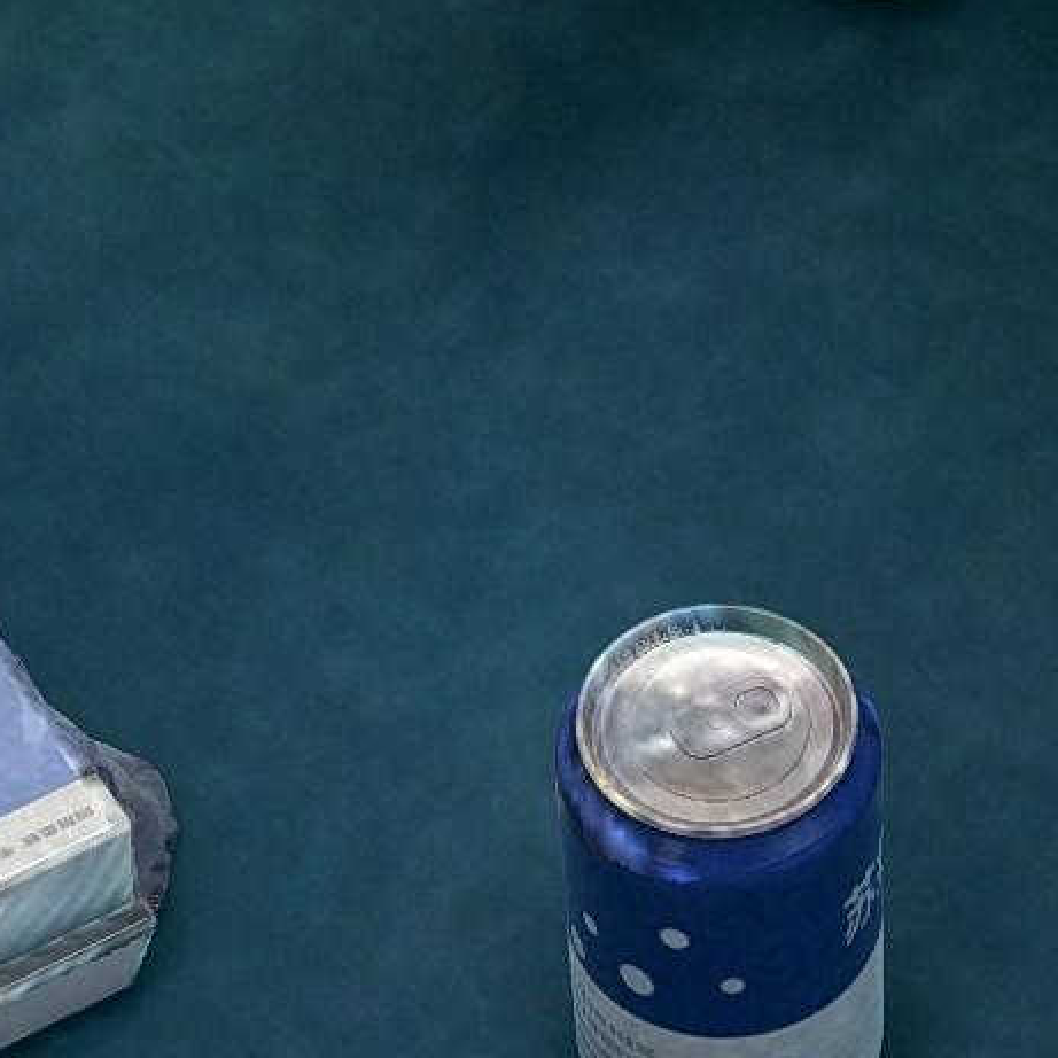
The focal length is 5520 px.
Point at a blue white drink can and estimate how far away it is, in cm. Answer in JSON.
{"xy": [753, 930], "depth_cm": 106.1}
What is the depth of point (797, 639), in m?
1.072
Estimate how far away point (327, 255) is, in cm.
129.4
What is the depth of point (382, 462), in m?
1.255
